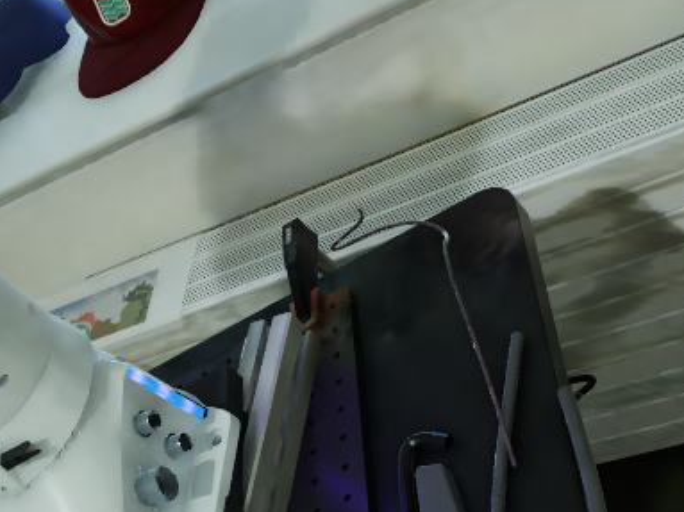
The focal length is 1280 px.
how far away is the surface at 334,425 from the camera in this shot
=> 89.3 centimeters.
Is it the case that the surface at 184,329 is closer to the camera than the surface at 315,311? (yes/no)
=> no
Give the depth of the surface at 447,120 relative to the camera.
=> Somewhere near 127.5 centimeters.
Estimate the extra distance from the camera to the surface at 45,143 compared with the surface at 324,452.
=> Just about 51.6 centimeters.
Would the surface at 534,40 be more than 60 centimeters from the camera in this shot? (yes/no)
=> yes
